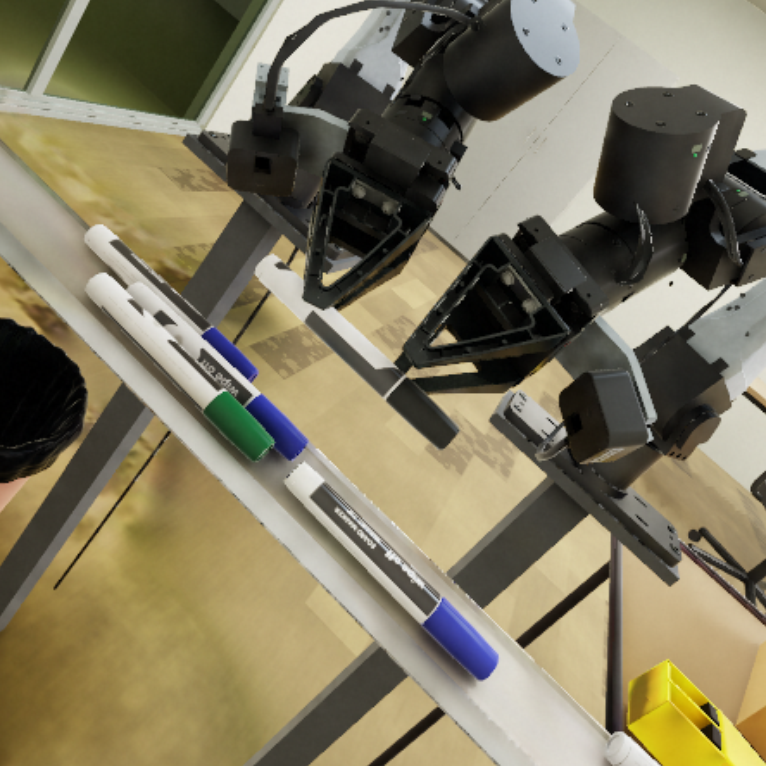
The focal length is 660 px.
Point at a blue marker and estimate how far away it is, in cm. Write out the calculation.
Location: (421, 599)
Endpoints: (292, 471), (433, 612)
Size in pixels = √((433 − 292)² + (612 − 471)²) = 199 px
True size ≈ 10.0 cm
Depth = focal length × true size / size in pixels = 660 × 10.0 / 199 = 33.2 cm
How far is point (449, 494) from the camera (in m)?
2.11
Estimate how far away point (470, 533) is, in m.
2.01
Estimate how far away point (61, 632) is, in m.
1.04
